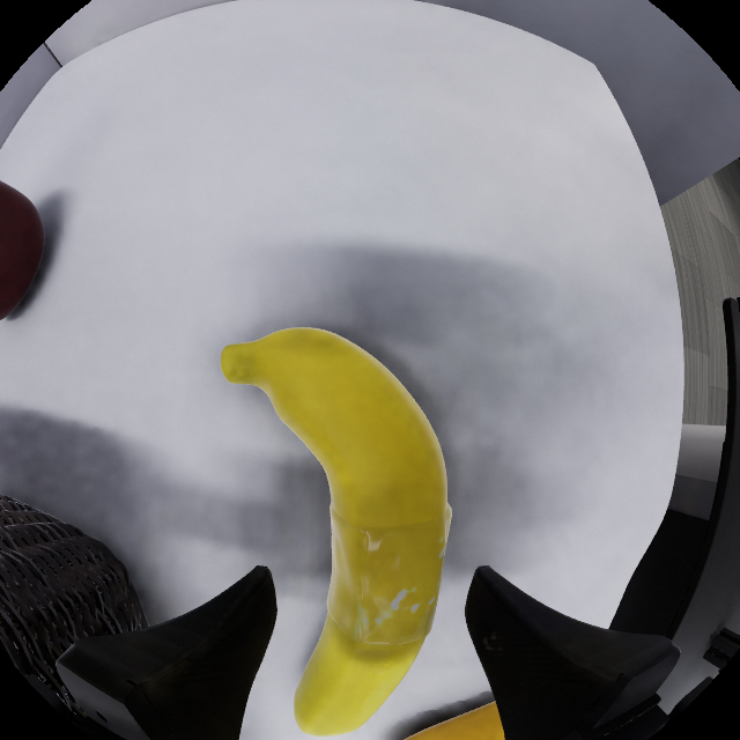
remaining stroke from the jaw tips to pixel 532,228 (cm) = 3
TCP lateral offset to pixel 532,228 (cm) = 7 to the right
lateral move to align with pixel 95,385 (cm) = 12 to the left
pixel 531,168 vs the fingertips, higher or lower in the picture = higher
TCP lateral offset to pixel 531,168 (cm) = 8 to the right
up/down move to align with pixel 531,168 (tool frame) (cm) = 18 up
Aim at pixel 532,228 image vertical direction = up
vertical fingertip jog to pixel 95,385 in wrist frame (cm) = 7 up
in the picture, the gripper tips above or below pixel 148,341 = below
